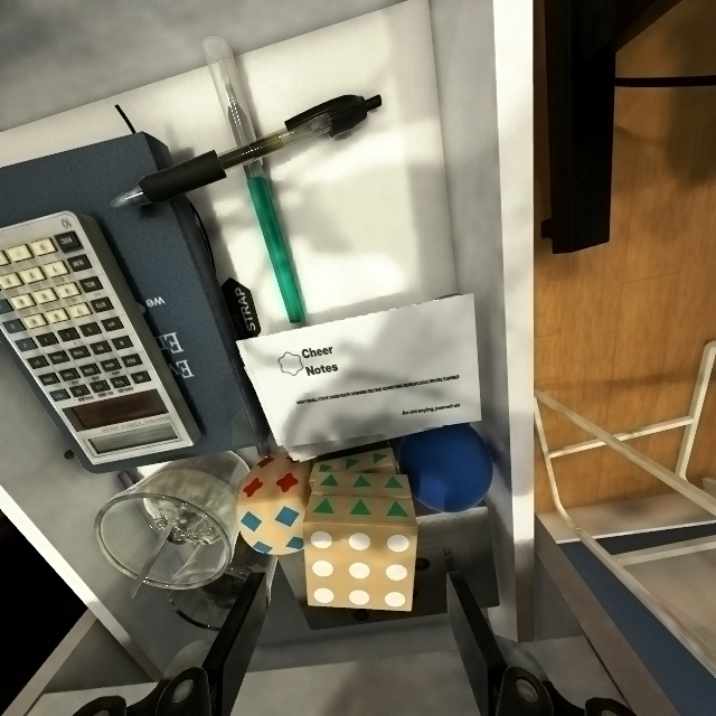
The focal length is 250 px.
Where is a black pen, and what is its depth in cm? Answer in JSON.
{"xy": [322, 114], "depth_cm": 12.5}
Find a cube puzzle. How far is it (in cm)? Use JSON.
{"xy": [355, 511], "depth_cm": 12.8}
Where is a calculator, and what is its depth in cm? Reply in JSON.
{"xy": [132, 396], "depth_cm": 14.9}
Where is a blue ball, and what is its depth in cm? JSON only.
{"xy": [450, 468], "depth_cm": 14.7}
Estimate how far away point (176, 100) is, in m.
0.137
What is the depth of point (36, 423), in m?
0.169
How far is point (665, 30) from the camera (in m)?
0.487
